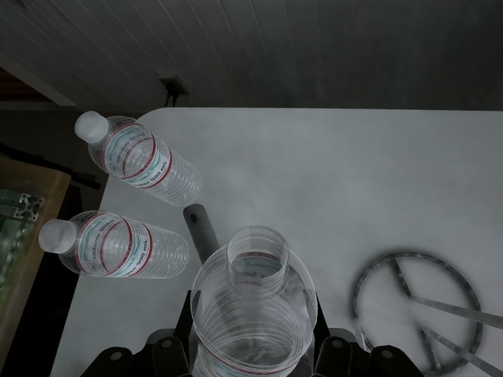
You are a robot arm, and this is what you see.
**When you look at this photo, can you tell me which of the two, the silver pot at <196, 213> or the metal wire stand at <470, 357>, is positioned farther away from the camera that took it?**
The silver pot.

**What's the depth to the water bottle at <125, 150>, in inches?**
11.7 in.

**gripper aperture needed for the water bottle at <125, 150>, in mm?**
59 mm.

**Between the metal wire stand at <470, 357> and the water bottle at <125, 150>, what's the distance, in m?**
0.310 m.

